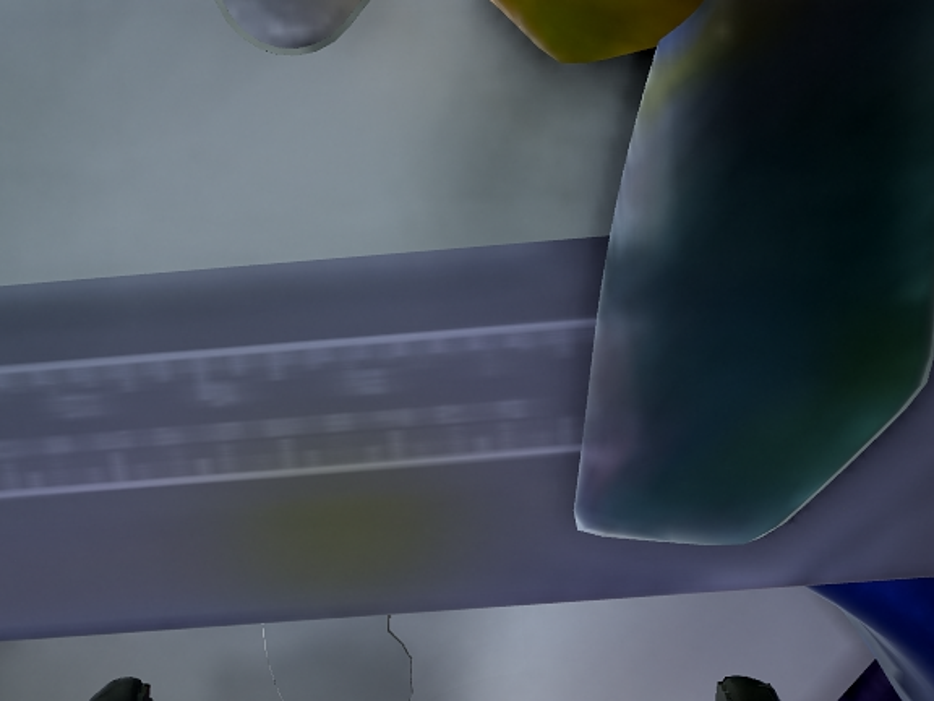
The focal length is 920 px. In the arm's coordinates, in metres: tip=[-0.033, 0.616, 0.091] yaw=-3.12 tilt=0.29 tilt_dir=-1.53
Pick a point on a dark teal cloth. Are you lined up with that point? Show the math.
Dark teal cloth: pixel (796, 143)
Going straight down, the gripper lands at: (437, 461)
Error right in the picture: about 0.054 m
Error up in the picture: about 0.057 m
Picture right, in the arm's axes = (cos(yaw), sin(yaw)) = (cos(-3.12), sin(-3.12)) = (-1.000, -0.022)
Picture up, in the arm's axes = (-sin(yaw), cos(yaw)) = (0.022, -1.000)
Move = error right * picture right + error up * picture up = 0.054 * (-1.000, -0.022) + 0.057 * (0.022, -1.000) = (-0.053, -0.058) m
Goal = tip + move = (-0.033, 0.616) + (-0.053, -0.058) = (-0.086, 0.558) m
Distance to move = sqrt((-0.053)^2 + (-0.058)^2) = 0.079 m
Lined up (within 0.02 m)? 0.079 >= 0.02, so no
